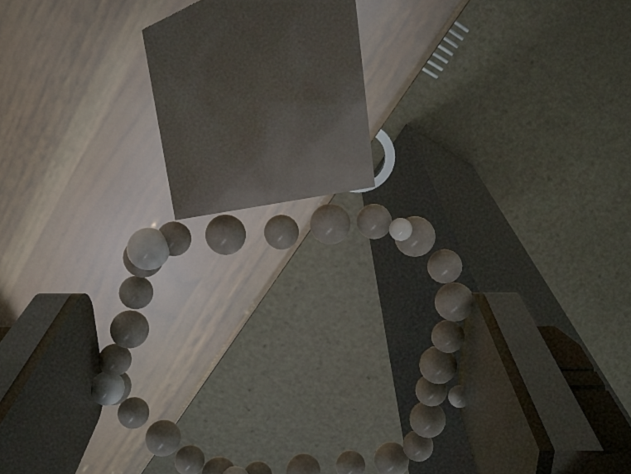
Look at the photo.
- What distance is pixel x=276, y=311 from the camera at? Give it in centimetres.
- 136.9 centimetres
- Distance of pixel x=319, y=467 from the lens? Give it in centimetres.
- 11.9 centimetres
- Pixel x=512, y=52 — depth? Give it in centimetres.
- 116.8 centimetres
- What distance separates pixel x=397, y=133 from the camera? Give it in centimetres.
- 122.4 centimetres
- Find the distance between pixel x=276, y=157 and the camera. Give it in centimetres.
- 9.5 centimetres
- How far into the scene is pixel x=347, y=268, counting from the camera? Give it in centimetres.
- 133.1 centimetres
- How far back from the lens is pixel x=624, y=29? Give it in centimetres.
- 115.3 centimetres
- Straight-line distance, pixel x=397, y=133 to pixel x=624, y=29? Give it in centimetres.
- 39.8 centimetres
